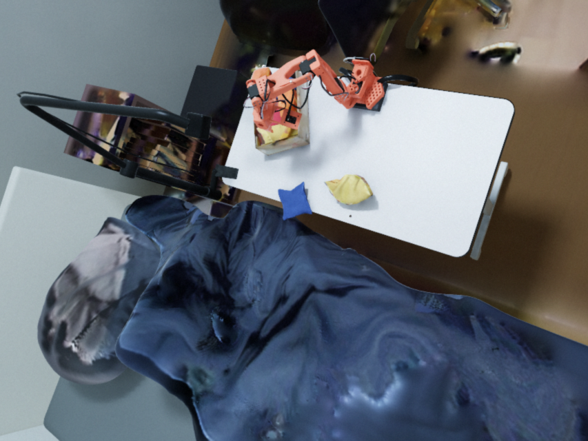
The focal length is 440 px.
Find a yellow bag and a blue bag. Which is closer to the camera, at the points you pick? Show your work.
Yellow bag: pixel (360, 189), depth ≈ 111.4 cm
Blue bag: pixel (297, 196), depth ≈ 123.8 cm
Depths: 111.4 < 123.8
Answer: yellow bag
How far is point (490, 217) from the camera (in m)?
1.512
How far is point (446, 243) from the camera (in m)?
1.060
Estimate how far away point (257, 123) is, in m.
1.114
